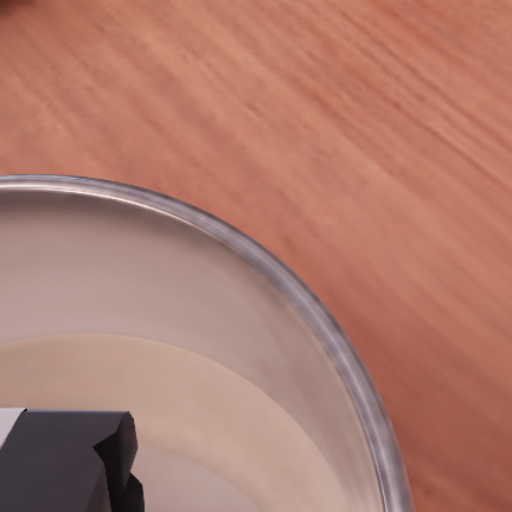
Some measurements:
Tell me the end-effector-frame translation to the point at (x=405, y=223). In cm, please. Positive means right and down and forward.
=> +1.0, +1.1, +8.5
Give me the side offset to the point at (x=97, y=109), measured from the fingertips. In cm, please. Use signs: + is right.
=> -5.7
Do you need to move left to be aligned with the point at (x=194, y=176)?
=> Yes.
